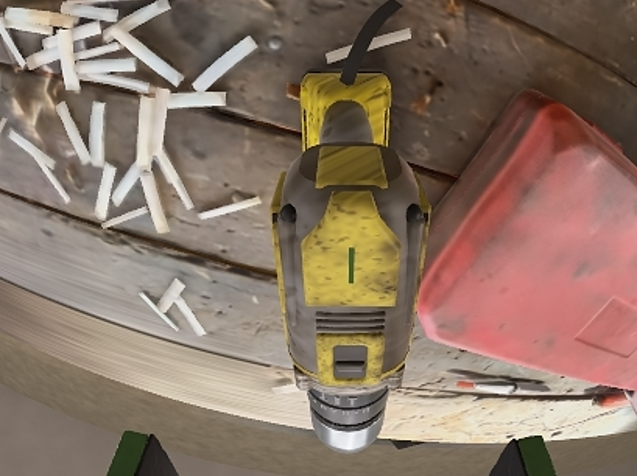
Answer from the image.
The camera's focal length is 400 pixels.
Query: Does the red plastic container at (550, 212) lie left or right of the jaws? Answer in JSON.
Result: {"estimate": "right"}
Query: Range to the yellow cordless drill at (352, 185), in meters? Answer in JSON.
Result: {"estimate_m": 0.118}
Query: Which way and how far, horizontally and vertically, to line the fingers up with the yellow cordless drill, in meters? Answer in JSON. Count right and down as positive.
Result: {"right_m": 0.006, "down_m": -0.053}
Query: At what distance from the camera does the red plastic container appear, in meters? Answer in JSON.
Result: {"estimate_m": 0.276}
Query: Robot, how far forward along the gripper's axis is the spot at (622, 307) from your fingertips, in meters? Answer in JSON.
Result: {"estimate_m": 0.198}
